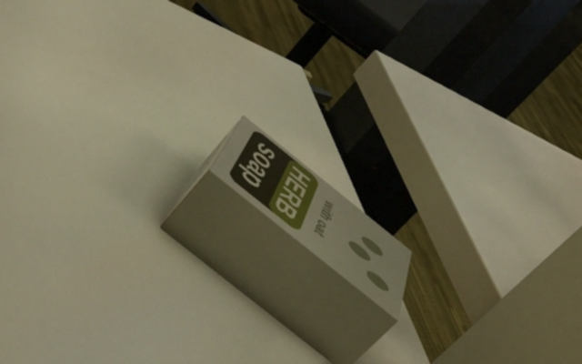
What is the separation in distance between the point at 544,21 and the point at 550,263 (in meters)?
0.662

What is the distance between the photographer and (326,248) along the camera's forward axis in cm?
54.5

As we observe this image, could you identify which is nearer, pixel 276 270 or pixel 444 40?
pixel 276 270

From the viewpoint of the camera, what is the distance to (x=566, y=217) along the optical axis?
2.704 ft

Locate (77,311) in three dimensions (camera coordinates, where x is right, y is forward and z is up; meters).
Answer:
(-0.087, 0.463, -0.053)

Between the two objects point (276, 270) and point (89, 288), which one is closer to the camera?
point (89, 288)

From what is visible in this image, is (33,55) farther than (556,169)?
No

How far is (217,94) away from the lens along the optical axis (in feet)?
2.258

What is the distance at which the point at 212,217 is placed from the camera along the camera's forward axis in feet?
1.760

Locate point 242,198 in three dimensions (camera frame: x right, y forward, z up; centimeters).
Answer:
(-2.3, 52.9, -0.8)

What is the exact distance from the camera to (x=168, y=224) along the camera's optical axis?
0.542 m

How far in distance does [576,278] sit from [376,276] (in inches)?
4.54

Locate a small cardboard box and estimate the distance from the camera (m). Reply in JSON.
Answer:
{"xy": [304, 271], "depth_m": 0.539}

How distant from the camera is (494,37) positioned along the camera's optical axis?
1197 mm

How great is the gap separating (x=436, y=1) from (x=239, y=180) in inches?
29.05

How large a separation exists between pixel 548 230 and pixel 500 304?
0.163 meters

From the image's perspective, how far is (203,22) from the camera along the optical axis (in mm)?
750

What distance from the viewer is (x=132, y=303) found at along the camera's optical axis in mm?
490
